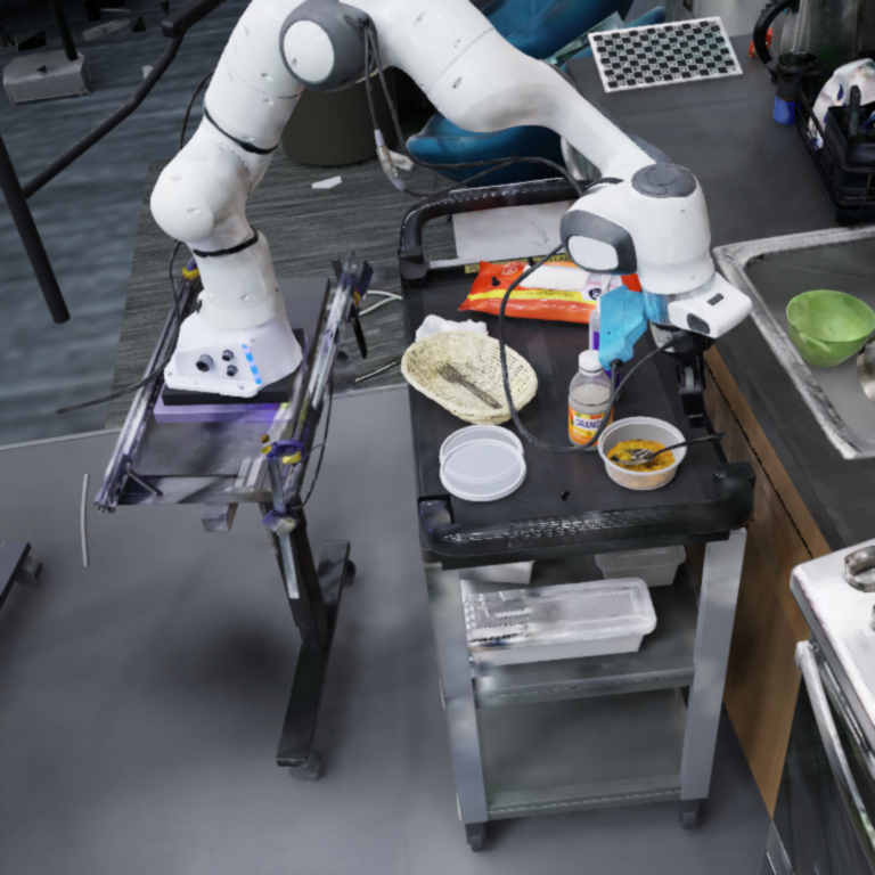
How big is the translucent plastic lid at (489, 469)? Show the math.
Physical span ≈ 12.0 cm
Opposite edges: (439, 469), (526, 469)
Span in pixels = 526 − 439 = 87 px
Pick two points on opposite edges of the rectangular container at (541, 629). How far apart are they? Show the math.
Physical span ≈ 11.4 cm
Opposite edges: (556, 585), (564, 658)
Span in pixels = √((564 − 556)² + (658 − 585)²) = 73 px
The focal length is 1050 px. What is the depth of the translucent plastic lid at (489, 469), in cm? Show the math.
Depth = focal length × physical span ÷ span in pixels = 1050 × 12.0 ÷ 87 = 144.8 cm
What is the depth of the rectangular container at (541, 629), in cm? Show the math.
Depth = focal length × physical span ÷ span in pixels = 1050 × 11.4 ÷ 73 = 164.0 cm
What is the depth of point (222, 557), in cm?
252.3
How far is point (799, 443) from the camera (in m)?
1.406
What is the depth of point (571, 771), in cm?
184.6
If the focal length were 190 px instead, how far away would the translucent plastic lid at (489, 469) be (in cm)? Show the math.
Depth = focal length × physical span ÷ span in pixels = 190 × 12.0 ÷ 87 = 26.2 cm
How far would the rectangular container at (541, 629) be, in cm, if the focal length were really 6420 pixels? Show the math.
Depth = focal length × physical span ÷ span in pixels = 6420 × 11.4 ÷ 73 = 1002.6 cm
